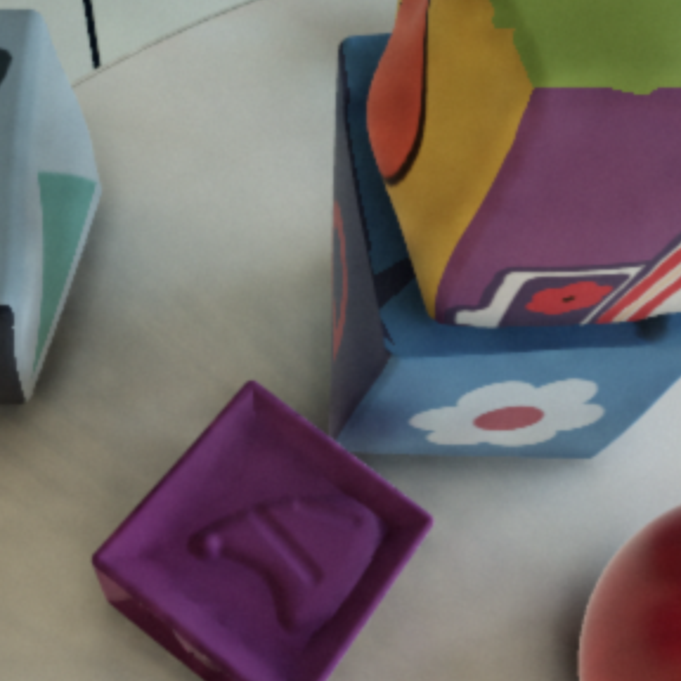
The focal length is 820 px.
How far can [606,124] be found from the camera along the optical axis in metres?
0.109

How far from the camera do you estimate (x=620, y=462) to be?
25.6cm

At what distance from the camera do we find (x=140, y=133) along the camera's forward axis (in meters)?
0.278

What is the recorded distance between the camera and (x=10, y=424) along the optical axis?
22.9 cm

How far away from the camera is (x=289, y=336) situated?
255mm

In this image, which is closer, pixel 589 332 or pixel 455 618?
pixel 589 332

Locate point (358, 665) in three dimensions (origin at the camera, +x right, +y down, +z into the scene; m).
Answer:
(0.005, 0.088, 0.217)

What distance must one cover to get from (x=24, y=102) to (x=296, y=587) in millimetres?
119

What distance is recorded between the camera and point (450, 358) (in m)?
0.167

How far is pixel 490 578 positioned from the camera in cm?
23.3

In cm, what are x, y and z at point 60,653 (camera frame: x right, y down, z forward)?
(-7.2, 8.0, 20.6)

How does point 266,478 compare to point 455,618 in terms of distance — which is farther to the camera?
point 455,618

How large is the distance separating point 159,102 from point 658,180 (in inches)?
8.08

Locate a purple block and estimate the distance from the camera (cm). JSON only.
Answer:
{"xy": [277, 589], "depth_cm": 17.2}

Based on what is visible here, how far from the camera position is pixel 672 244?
5.52 inches

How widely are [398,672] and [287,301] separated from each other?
11.5 centimetres

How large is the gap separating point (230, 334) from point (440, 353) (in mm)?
101

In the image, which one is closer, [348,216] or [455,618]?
[348,216]
